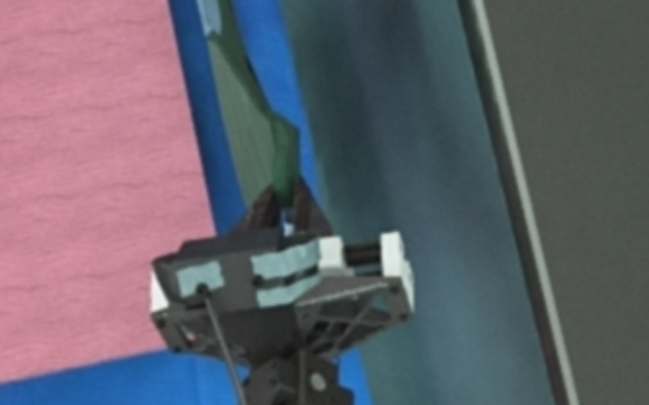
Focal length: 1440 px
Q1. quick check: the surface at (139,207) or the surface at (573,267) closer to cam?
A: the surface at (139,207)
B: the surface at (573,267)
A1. A

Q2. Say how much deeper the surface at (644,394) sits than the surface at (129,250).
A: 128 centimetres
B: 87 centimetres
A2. B

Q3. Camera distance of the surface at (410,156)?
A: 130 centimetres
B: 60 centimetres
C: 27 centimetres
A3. A

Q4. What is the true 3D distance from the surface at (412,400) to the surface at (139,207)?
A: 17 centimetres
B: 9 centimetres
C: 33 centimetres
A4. C

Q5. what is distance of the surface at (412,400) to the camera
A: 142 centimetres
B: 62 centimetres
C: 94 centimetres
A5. A

